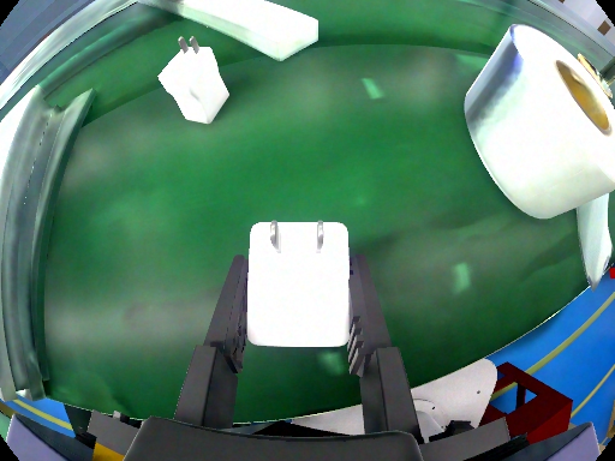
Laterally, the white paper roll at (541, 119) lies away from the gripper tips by 171 mm right.
